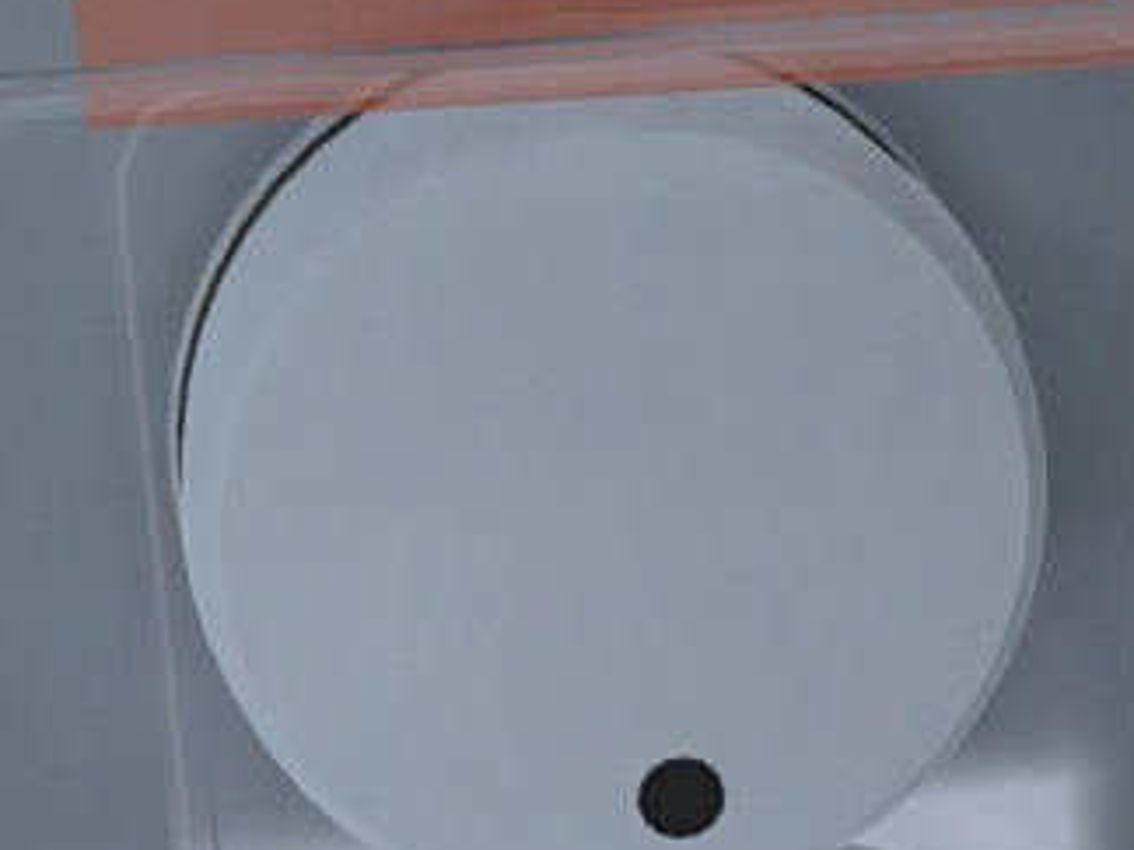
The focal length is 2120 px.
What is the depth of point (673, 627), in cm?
20.8
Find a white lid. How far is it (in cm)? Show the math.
Location: (502, 515)
Edge pixels: (182, 533), (1046, 479)
Span in the image = sqrt((1046 - 182)**2 + (533 - 479)**2) = 866 px
Actual span ~ 8.3 cm
Distance from the camera = focal length * actual span / span in the image = 2120 * 8.3 / 866 = 20.3 cm
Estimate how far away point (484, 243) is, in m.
0.195
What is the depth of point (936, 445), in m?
0.203
